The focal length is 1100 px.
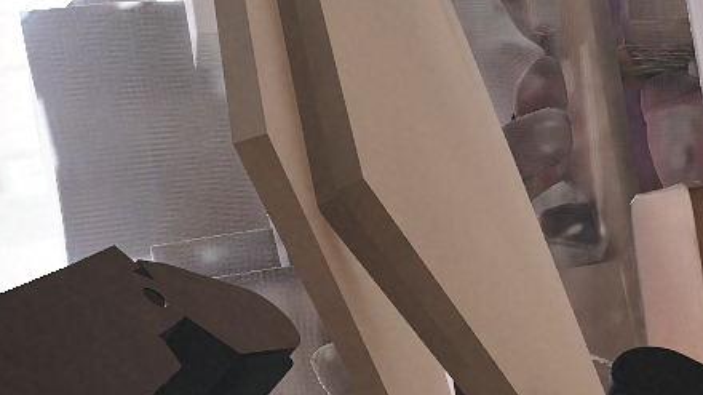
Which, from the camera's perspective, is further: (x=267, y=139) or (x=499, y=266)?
(x=499, y=266)

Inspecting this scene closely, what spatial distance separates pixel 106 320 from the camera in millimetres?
144

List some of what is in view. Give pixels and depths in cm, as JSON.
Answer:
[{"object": "cardboard sheet", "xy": [369, 319], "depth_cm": 13.4}]

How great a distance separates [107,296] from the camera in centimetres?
15.0

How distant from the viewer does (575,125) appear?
195.6 centimetres

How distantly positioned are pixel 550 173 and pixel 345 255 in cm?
203.0

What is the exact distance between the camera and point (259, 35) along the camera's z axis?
0.371ft

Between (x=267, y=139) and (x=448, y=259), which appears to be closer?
(x=267, y=139)

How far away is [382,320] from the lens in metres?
0.15

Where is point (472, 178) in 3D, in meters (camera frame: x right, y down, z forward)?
(0.023, -0.004, 0.207)

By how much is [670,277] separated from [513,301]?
1305 mm

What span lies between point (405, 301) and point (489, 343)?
1.8cm

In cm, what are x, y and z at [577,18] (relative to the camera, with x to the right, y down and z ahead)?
(39.1, -31.0, 189.1)

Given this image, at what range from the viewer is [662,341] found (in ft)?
4.76

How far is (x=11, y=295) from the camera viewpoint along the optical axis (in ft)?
0.44

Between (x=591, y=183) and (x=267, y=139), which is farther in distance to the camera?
(x=591, y=183)

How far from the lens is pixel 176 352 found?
0.542 ft
